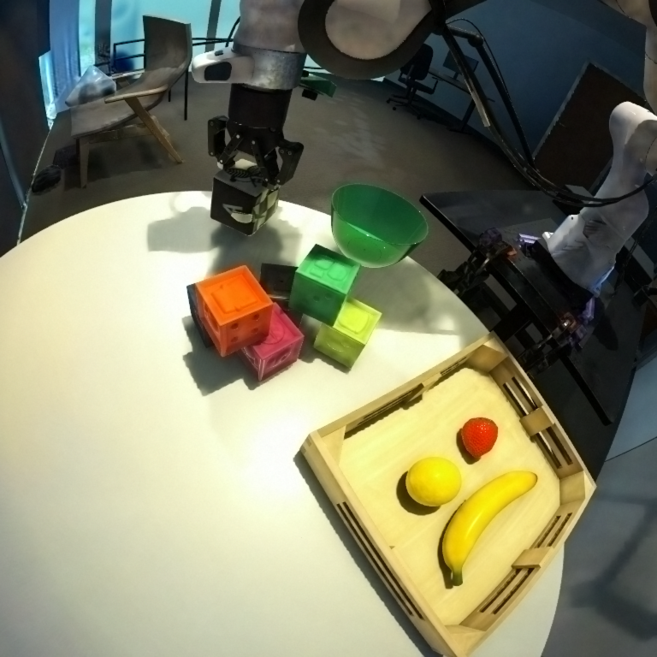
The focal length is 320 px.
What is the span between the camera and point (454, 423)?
371mm

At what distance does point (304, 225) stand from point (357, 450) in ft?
1.210

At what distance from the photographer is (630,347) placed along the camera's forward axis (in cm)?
56.4

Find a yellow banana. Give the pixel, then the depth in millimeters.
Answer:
[464, 523], 271 millimeters

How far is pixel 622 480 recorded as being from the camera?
3.198ft

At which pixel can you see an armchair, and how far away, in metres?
(107, 115), 1.399 metres

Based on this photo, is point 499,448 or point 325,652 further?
point 499,448

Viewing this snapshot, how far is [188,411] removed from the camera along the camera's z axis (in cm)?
31.0

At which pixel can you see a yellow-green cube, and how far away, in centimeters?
(334,338), 36.8 centimeters

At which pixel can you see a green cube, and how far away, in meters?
[322, 281], 0.309 meters

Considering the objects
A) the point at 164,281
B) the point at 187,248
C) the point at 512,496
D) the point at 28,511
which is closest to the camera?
the point at 28,511

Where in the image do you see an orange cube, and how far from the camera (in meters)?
(240, 301), 0.275 meters

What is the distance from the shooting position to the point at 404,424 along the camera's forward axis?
355 millimetres

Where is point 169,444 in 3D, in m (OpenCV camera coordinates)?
(-0.159, 0.116, 0.285)

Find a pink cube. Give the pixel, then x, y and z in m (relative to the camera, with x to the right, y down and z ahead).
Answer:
(267,356), at (-0.059, 0.027, 0.310)

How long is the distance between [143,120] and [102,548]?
80.93 inches

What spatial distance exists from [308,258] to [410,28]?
23.8 centimetres

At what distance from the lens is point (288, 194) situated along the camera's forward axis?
184.9 cm

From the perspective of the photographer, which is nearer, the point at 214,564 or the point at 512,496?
the point at 214,564

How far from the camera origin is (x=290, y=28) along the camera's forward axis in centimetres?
22.6

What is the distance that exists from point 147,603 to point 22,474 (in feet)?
0.614

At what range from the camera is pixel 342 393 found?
366 millimetres

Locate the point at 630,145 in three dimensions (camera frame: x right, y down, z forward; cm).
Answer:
(54.5, -33.0, 33.2)
